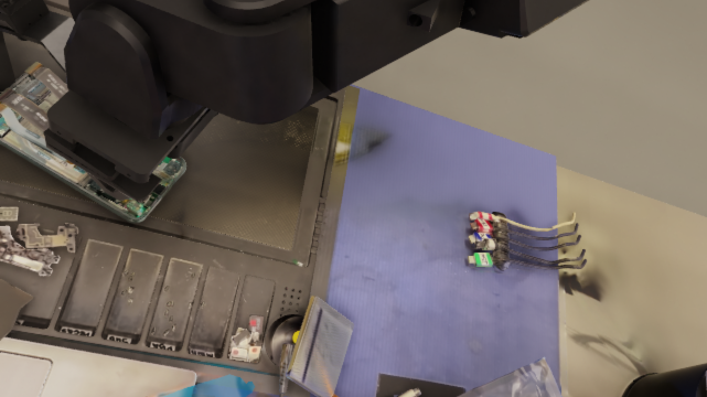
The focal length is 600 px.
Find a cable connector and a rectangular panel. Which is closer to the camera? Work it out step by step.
Cable connector: at (492, 245), depth ≈ 60.9 cm
Rectangular panel: at (314, 342), depth ≈ 48.0 cm
Comparison: 48.0 < 60.9
Answer: rectangular panel
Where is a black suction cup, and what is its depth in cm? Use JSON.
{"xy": [289, 331], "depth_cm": 48.0}
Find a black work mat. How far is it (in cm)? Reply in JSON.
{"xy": [247, 235], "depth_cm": 51.4}
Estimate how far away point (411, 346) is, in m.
0.546
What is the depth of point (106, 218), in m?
0.471
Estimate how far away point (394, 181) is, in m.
0.606
